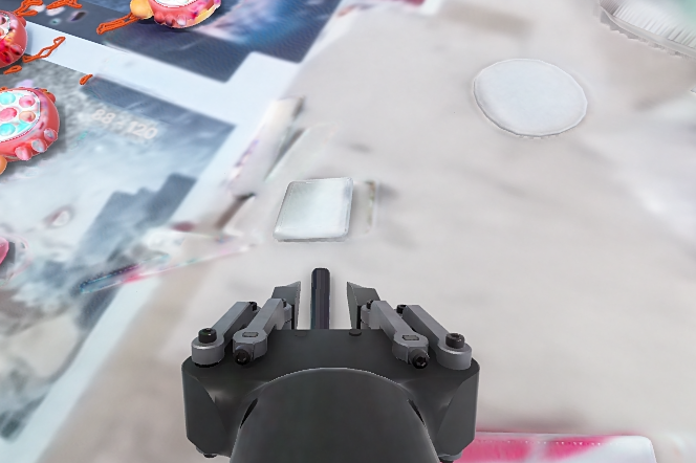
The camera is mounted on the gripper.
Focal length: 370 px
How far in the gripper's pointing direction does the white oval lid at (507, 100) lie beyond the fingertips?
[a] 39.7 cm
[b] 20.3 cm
b
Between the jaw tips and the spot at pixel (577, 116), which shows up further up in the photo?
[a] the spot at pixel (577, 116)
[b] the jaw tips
a
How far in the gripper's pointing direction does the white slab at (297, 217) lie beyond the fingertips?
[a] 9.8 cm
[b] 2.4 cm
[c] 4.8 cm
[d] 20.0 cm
a
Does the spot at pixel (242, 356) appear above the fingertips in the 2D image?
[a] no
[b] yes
a
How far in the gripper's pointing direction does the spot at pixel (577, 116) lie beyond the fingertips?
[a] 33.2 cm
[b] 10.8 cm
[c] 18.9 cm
c
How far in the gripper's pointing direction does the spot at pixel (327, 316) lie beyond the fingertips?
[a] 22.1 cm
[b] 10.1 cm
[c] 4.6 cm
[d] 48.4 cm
c
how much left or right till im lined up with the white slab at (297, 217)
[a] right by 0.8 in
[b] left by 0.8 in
b
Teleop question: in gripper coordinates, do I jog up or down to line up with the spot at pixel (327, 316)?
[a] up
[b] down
b
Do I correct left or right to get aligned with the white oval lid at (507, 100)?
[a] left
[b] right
b
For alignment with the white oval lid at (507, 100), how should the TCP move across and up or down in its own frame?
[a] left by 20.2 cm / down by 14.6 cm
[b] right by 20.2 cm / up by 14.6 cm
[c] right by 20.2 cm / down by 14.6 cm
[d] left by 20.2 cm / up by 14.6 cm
b
